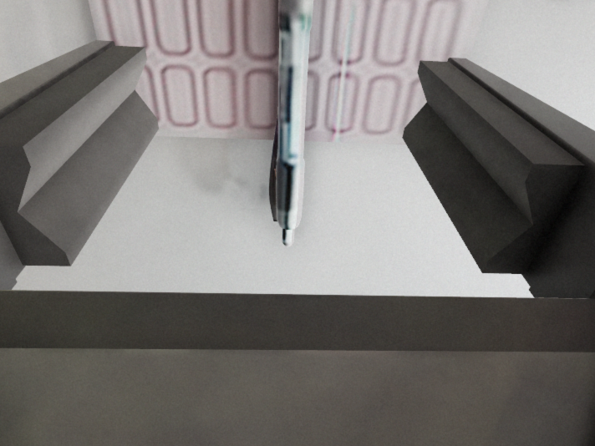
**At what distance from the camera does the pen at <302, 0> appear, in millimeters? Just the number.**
110

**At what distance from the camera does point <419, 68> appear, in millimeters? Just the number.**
98

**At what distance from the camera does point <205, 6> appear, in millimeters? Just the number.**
120

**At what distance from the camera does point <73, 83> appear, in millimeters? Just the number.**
70

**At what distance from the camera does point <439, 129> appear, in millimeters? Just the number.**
94

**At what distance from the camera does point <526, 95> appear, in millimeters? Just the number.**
76

